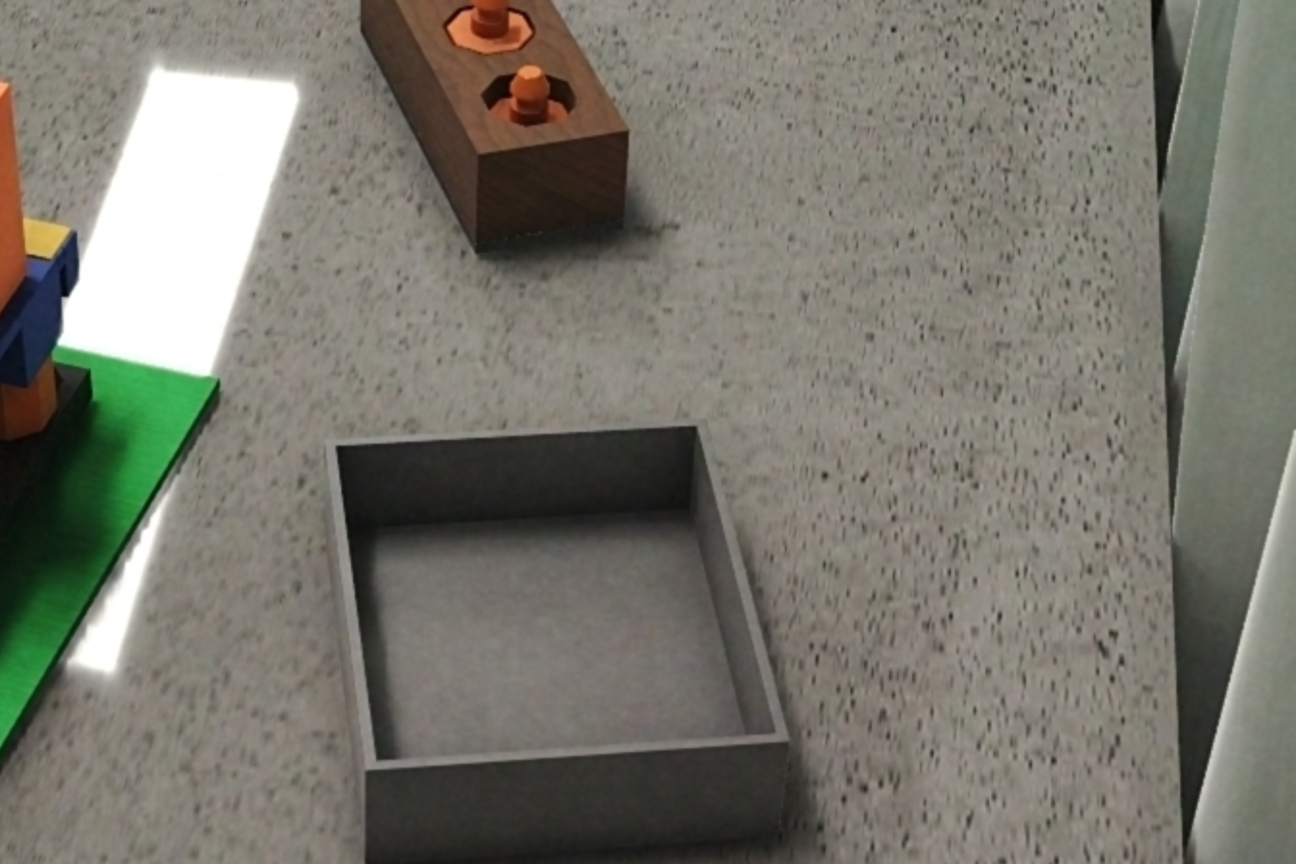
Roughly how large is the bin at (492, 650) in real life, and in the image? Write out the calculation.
True size: about 10.7 cm
Edge pixels: (339, 653), (759, 622)
Apparent size = sqrt((759 - 339)^2 + (653 - 622)^2) = 421 px
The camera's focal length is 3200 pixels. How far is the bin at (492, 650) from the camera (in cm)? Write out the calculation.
Depth = focal length * true size / apparent size = 3200 * 10.7 / 421 = 81.3 cm
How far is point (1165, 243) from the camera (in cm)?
101.6
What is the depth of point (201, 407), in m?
0.912
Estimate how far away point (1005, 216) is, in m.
1.003
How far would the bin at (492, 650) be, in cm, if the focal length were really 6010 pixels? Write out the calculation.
Depth = focal length * true size / apparent size = 6010 * 10.7 / 421 = 152.7 cm
